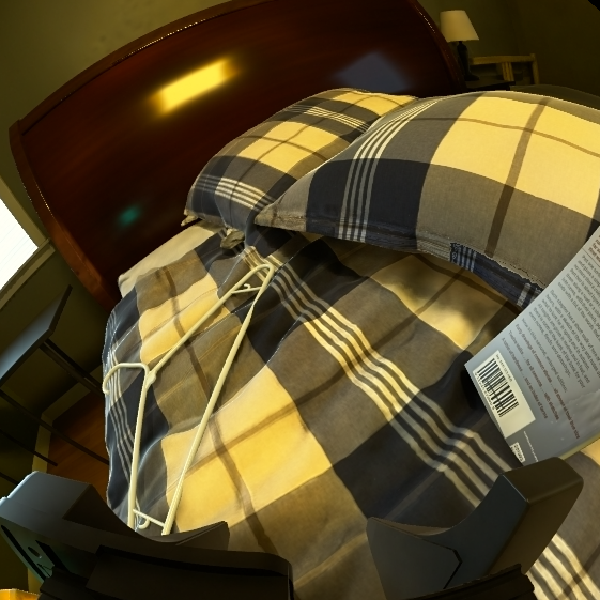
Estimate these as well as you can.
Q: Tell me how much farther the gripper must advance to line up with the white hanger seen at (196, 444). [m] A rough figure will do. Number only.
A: 0.13
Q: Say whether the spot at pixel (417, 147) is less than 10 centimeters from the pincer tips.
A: no
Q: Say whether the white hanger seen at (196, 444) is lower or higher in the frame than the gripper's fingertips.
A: higher
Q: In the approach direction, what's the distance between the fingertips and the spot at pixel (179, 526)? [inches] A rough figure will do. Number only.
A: 3
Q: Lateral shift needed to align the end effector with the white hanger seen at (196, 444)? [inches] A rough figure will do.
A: left by 4
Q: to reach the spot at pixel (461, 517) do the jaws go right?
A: yes
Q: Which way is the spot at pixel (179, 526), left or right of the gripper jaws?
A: left
